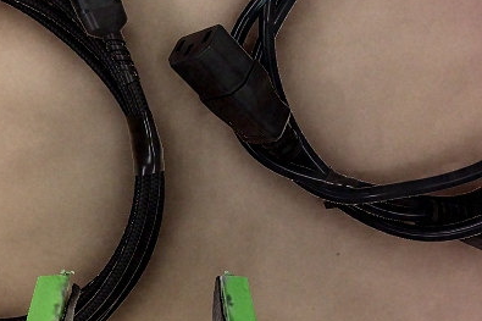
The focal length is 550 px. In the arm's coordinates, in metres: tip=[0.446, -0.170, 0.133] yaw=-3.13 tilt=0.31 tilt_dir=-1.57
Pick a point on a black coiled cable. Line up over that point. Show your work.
Black coiled cable: at (104, 51)
Going straight down, the gripper lands at: (144, 246)
Gap right in the picture ≈ -0.016 m
Gap up in the picture ≈ 0.076 m
Picture right, in the arm's axes = (cos(yaw), sin(yaw)) = (cos(-3.13), sin(-3.13)) = (-1.000, -0.012)
Picture up, in the arm's axes = (-sin(yaw), cos(yaw)) = (0.012, -1.000)
Move = gap right × picture right + gap up × picture up = -0.016 × (-1.000, -0.012) + 0.076 × (0.012, -1.000) = (0.017, -0.076) m
Goal = tip + move = (0.446, -0.170) + (0.017, -0.076) = (0.463, -0.246) m
Distance to move = √(0.017² + (-0.076)²) = 0.078 m
Lined up to begin with (within 0.02 m)? 0.078 ≥ 0.02, so no
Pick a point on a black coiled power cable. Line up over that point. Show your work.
Black coiled power cable: at (214, 55)
Going straight down, the gripper lands at: (144, 246)
Gap right in the picture ≈ 0.022 m
Gap up in the picture ≈ 0.073 m
Picture right, in the arm's axes = (cos(yaw), sin(yaw)) = (cos(-3.13), sin(-3.13)) = (-1.000, -0.012)
Picture up, in the arm's axes = (-sin(yaw), cos(yaw)) = (0.012, -1.000)
Move = gap right × picture right + gap up × picture up = 0.022 × (-1.000, -0.012) + 0.073 × (0.012, -1.000) = (-0.021, -0.073) m
Goal = tip + move = (0.446, -0.170) + (-0.021, -0.073) = (0.425, -0.243) m
Distance to move = √((-0.021)² + (-0.073)²) = 0.076 m
Lined up to begin with (within 0.02 m)? 0.076 ≥ 0.02, so no
